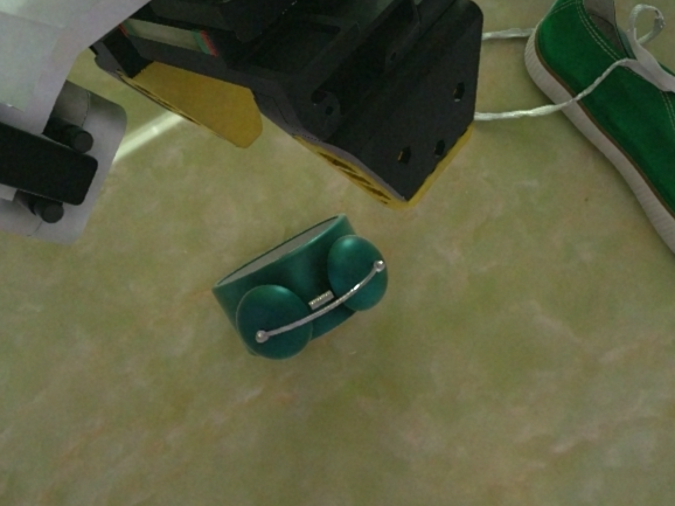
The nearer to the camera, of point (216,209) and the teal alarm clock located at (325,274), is the teal alarm clock located at (325,274).
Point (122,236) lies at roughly 14.2 in from the camera.
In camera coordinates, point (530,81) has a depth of 16.3 in.
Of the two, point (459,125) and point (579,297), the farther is point (579,297).
